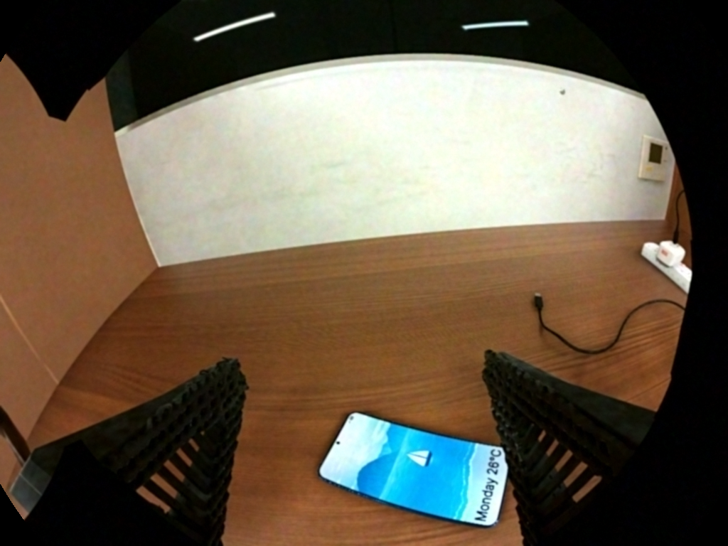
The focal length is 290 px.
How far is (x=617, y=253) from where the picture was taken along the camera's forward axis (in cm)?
46.0

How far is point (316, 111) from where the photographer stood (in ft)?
1.577

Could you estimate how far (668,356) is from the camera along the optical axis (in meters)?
0.227

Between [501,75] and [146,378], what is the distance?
81.1 centimetres

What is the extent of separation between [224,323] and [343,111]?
426 millimetres

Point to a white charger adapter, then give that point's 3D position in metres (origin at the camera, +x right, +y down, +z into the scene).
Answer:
[664,251], at (0.605, -0.044, 0.357)

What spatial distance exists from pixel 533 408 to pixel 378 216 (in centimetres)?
55.5

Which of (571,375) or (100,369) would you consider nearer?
(571,375)

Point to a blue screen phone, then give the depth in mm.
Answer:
(384, 478), 199 mm

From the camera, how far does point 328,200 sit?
22.62 inches

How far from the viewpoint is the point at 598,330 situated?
30.3cm

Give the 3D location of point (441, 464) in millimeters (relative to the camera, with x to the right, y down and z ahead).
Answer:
(66, 162, 202)

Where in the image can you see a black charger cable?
[549,330]

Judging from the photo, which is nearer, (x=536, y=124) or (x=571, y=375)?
(x=571, y=375)

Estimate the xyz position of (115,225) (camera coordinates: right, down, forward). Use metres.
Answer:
(-0.564, -0.109, 0.481)

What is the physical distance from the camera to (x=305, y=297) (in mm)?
453

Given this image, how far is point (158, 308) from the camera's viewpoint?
0.463 metres

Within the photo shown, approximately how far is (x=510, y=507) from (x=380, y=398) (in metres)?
0.170

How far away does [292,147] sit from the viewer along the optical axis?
20.26 inches

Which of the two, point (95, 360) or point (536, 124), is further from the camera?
point (536, 124)
